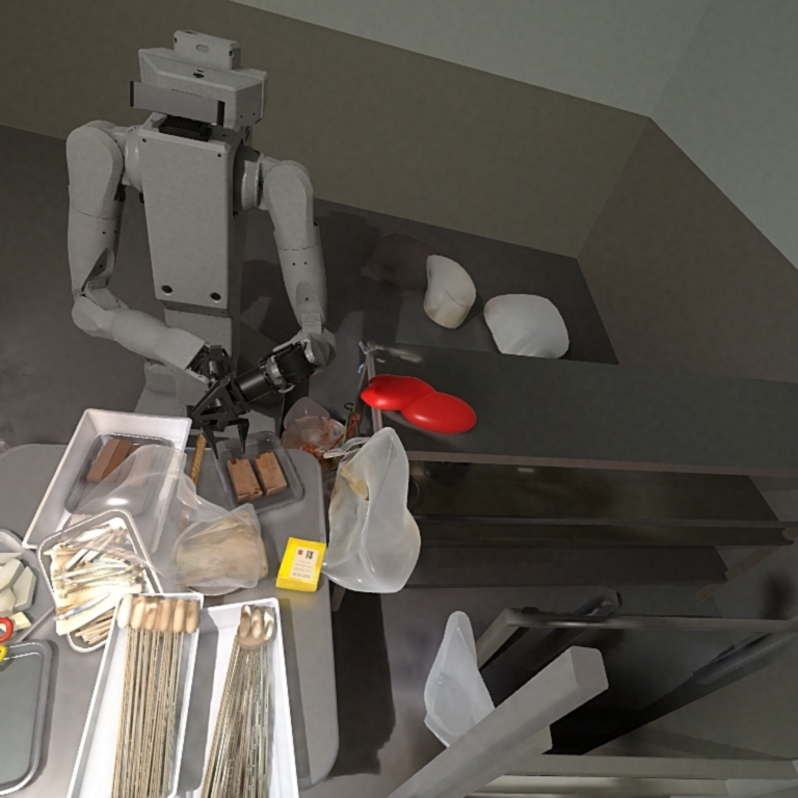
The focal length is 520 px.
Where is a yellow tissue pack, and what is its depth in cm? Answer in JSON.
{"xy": [303, 565], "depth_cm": 120.4}
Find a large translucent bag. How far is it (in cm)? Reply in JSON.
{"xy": [354, 549], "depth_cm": 120.0}
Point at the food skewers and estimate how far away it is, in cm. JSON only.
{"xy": [251, 637], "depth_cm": 103.4}
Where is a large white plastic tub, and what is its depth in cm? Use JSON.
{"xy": [49, 511], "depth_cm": 115.8}
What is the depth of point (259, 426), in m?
1.911
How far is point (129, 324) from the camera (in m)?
1.333
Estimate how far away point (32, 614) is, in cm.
105.3
